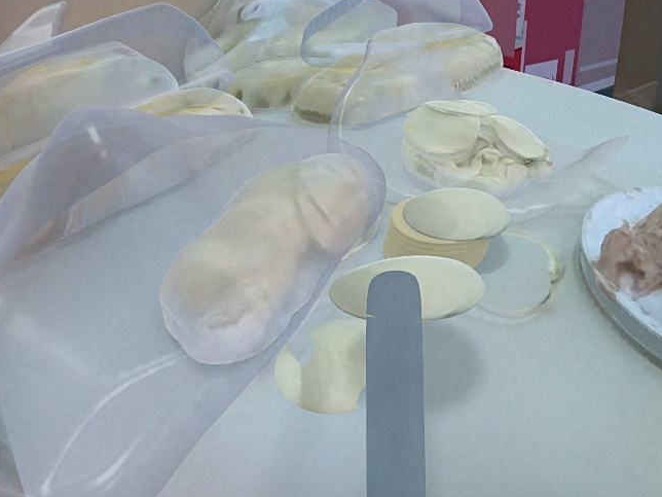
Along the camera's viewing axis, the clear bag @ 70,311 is 20.5 cm out.
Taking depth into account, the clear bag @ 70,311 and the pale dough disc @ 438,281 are 17.1 cm apart.
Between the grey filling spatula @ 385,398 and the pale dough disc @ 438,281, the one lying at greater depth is the pale dough disc.
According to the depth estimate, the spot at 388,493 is 11.2 cm from the camera.
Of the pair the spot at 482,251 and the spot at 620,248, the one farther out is the spot at 482,251.
